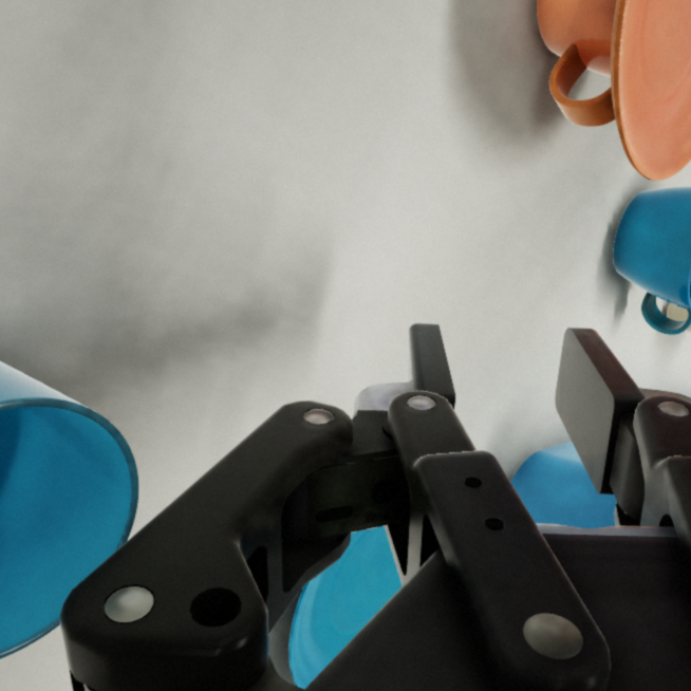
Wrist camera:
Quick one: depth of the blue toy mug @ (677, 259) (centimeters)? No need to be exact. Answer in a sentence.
The camera is separated from the blue toy mug @ (677, 259) by 32 cm.

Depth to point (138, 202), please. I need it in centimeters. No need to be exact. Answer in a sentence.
The z-distance from the camera to point (138, 202) is 16 cm.

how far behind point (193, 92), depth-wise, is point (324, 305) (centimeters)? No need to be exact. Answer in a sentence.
The front-to-back separation from point (193, 92) back to point (324, 305) is 5 cm.

